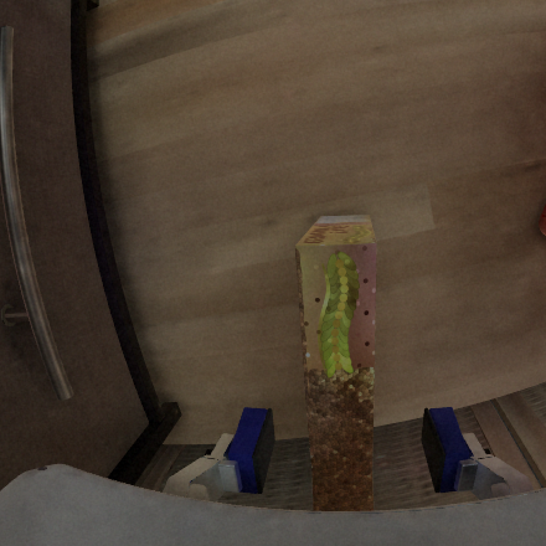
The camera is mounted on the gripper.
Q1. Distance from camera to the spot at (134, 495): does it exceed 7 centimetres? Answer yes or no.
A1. Yes

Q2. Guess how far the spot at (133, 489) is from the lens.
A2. 10.5 centimetres

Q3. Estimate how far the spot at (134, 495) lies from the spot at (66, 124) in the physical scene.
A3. 24.5 centimetres

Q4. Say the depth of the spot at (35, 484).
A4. 9.8 centimetres

